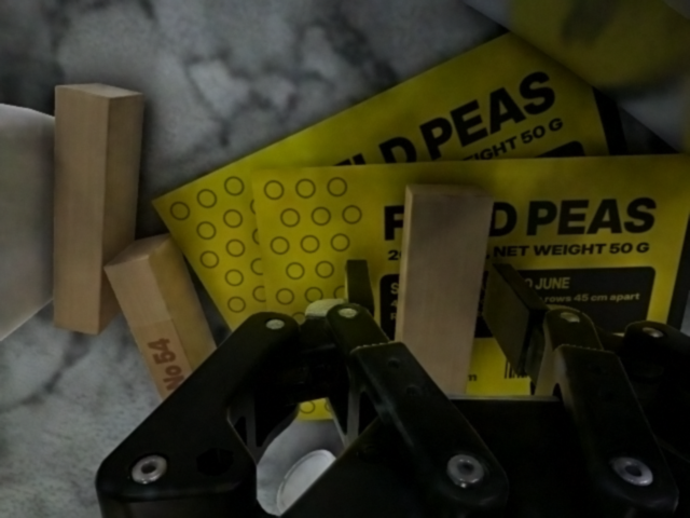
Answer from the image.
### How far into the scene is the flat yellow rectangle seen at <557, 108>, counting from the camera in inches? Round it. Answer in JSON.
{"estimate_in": 6}

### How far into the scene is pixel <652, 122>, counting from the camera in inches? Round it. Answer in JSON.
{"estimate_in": 6}

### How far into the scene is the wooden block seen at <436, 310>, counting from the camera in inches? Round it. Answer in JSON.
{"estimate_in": 6}

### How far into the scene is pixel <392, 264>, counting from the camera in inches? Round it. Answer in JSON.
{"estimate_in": 7}

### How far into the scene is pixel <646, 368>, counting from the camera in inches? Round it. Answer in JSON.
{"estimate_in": 5}

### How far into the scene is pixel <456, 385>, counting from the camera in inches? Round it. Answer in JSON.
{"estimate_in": 7}

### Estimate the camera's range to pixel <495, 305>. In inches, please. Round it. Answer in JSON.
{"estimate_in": 6}

